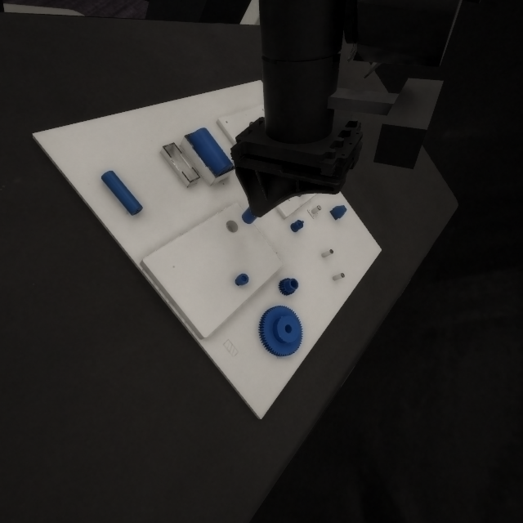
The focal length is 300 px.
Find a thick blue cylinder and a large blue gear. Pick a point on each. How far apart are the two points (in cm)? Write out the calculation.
Thick blue cylinder: at (207, 153), depth ≈ 37.6 cm
Large blue gear: at (278, 333), depth ≈ 35.5 cm
Gap in the image plane ≈ 24.0 cm
Depth gap = 37.6 - 35.5 = 2.1 cm
Total distance = sqrt(gap in the image plane^2 + depth gap^2) = sqrt(24.0^2 + 2.1^2) = 24.1 cm
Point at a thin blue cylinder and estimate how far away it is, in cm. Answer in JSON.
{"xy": [125, 194], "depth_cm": 31.4}
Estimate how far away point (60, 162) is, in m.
0.304
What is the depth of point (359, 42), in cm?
17.3
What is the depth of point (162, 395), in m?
0.290
